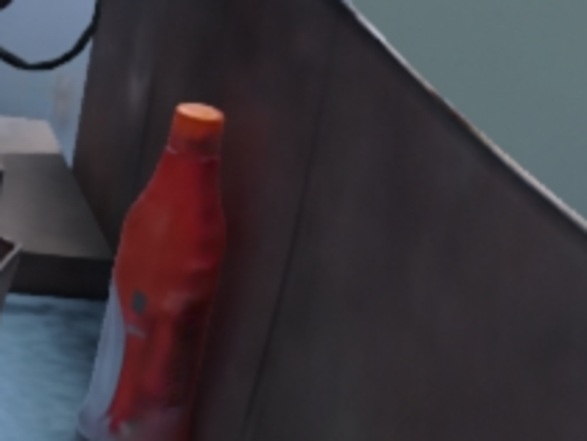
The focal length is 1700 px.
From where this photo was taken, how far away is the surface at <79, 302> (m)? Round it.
1.7 m

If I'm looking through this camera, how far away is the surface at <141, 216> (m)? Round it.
1.3 m

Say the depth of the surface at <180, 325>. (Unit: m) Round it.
1.3 m

